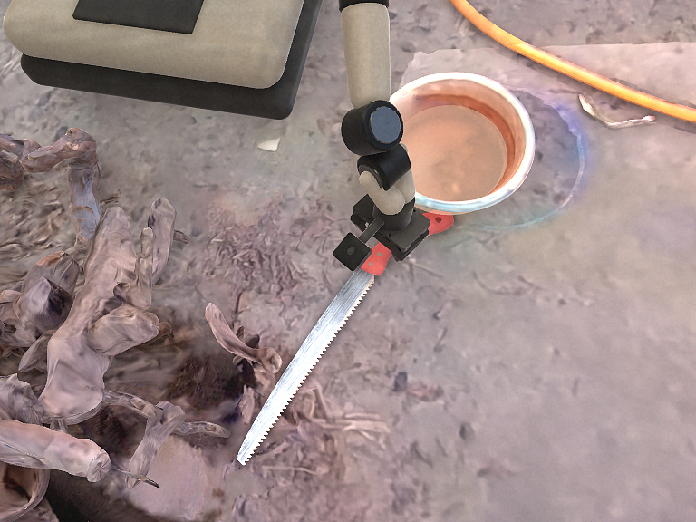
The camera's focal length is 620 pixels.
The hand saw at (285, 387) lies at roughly 948 mm from the camera.
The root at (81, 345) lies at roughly 737 mm from the camera.
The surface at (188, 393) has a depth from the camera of 942 mm.
